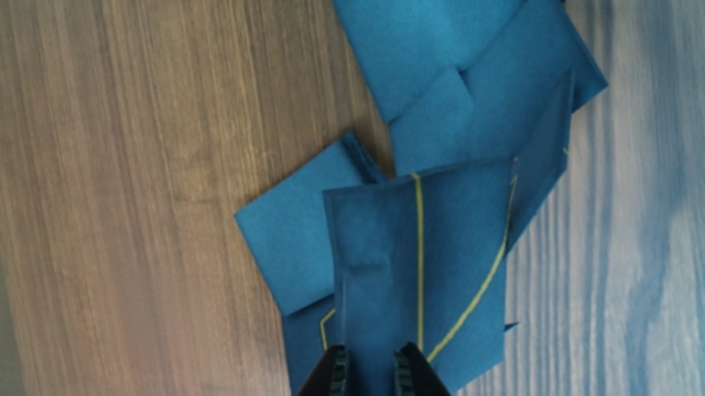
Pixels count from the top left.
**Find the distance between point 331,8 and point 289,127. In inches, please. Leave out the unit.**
3.5

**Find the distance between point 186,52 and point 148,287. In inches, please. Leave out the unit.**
8.5

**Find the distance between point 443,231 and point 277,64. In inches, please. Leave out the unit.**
10.1

